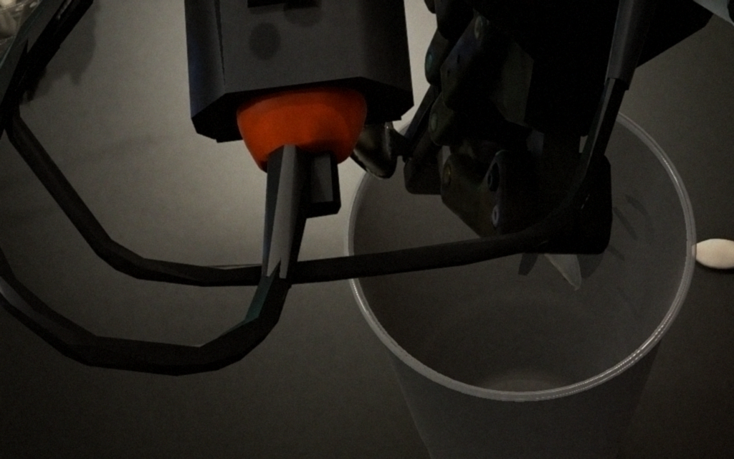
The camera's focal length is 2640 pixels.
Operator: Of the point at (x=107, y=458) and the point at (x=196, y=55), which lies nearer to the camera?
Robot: the point at (x=196, y=55)
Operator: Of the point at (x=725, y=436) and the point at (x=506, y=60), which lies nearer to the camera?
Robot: the point at (x=506, y=60)
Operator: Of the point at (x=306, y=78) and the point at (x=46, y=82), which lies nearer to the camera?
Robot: the point at (x=306, y=78)
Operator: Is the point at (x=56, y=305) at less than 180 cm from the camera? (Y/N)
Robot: Y
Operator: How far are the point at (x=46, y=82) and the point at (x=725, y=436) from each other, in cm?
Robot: about 27.9 cm
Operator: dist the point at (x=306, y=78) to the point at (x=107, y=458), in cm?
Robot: about 40.6 cm
